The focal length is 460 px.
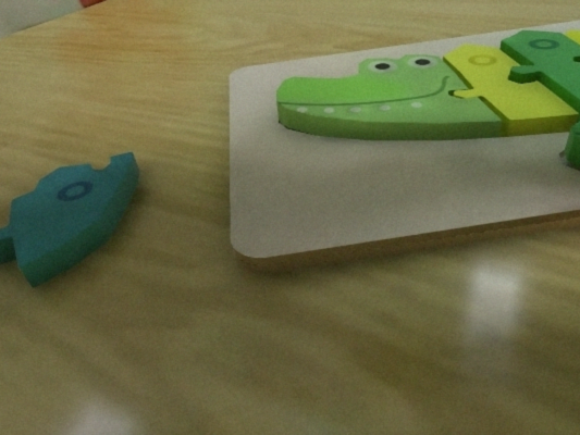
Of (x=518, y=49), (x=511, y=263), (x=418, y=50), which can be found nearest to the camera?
(x=511, y=263)

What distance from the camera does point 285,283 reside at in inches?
4.18

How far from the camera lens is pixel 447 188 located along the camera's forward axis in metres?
0.117

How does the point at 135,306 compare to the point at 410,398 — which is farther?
the point at 135,306

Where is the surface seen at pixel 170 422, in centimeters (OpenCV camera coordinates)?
(-2.1, 3.7, 8.3)

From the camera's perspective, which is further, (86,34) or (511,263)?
(86,34)

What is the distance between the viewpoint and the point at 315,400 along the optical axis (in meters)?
0.082

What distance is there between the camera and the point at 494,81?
0.494 ft

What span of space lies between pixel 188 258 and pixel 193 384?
0.121ft

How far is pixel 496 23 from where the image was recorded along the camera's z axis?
234 mm

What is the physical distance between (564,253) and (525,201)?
15 mm

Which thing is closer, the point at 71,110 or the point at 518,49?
the point at 518,49

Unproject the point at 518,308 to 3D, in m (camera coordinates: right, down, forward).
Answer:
(0.047, 0.019, 0.093)

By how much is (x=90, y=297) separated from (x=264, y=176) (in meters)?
0.055

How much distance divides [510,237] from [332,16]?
211mm

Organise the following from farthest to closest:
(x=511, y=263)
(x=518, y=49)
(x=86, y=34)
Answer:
(x=86, y=34)
(x=518, y=49)
(x=511, y=263)

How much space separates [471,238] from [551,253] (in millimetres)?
18

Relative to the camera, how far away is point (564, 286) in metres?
0.096

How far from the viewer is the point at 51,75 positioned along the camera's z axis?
0.246m

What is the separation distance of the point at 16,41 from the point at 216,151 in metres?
0.237

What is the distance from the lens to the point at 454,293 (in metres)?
0.098

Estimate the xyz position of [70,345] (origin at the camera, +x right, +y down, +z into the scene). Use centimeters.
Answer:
(-4.7, 2.7, 10.0)

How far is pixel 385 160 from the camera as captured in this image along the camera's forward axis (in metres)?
0.132
